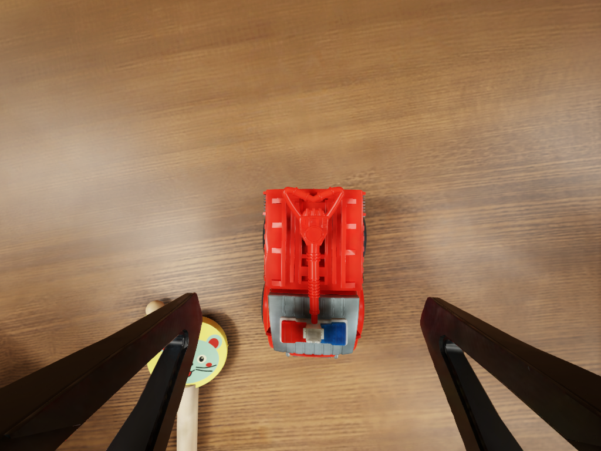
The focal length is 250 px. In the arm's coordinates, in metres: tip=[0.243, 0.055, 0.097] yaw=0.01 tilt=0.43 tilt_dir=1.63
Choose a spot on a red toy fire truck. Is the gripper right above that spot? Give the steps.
Red toy fire truck: at (301, 303)
Where the gripper would land: (310, 301)
Gap right in the picture ≈ -0.004 m
Gap up in the picture ≈ -0.003 m
Picture right, in the arm's axes = (cos(yaw), sin(yaw)) = (cos(0.01), sin(0.01)) = (1.000, 0.010)
Picture up, in the arm's axes = (-sin(yaw), cos(yaw)) = (-0.010, 1.000)
Move = gap right · picture right + gap up · picture up = -0.004 · (1.000, 0.010) + (-0.003) · (-0.010, 1.000) = (-0.004, -0.003) m
Goal = tip + move = (0.243, 0.055) + (-0.004, -0.003) = (0.239, 0.052) m
Length of the move = √((-0.004)² + (-0.003)²) = 0.005 m
Lined up (within 0.02 m)? 0.005 < 0.02, so yes
